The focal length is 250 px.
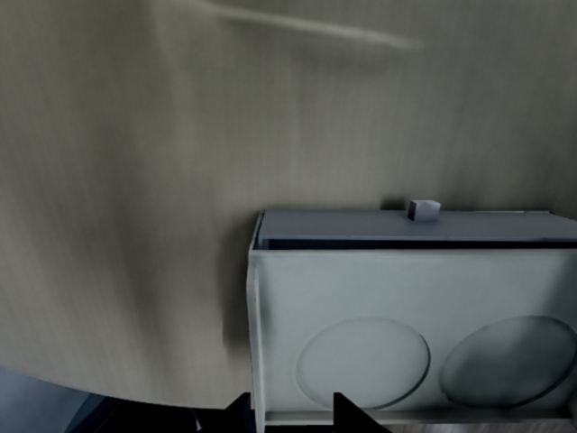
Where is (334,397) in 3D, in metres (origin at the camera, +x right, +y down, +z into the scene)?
(0.018, 0.070, 0.096)

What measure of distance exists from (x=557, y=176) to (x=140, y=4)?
13.06 inches

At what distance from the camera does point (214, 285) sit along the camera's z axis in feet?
0.778

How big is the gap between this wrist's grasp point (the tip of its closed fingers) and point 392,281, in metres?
0.087

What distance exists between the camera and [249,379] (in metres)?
0.284

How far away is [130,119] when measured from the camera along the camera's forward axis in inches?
7.21

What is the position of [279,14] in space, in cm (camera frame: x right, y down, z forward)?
(-0.6, -13.1, 16.1)

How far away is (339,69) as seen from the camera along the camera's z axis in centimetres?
17.3

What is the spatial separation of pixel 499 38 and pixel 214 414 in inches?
37.02

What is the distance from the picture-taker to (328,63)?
0.561 feet

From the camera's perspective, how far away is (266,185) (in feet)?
0.663

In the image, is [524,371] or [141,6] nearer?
[141,6]

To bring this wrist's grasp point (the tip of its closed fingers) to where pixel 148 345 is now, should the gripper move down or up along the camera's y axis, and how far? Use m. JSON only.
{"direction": "down", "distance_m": 0.060}

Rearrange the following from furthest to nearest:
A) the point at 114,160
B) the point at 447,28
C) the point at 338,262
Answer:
the point at 114,160, the point at 447,28, the point at 338,262

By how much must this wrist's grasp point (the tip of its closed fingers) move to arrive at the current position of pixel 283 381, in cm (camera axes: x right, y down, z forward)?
(-0.5, 4.1, 7.9)

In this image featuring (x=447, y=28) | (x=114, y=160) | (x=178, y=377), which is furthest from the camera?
(x=178, y=377)

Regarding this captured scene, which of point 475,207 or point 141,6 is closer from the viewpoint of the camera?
point 141,6

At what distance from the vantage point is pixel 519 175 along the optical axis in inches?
7.89

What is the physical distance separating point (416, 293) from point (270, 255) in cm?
9.3

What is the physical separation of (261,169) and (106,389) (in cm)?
31.8

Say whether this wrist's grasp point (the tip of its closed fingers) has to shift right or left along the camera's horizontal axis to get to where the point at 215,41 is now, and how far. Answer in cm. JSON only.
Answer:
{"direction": "left", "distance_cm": 5.1}

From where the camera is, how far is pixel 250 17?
0.529 ft

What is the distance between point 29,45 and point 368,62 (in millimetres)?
229

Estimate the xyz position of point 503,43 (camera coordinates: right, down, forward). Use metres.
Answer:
(0.145, -0.117, 0.168)

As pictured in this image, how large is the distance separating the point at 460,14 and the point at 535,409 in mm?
294

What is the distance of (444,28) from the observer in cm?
16.4

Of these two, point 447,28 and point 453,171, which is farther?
point 453,171
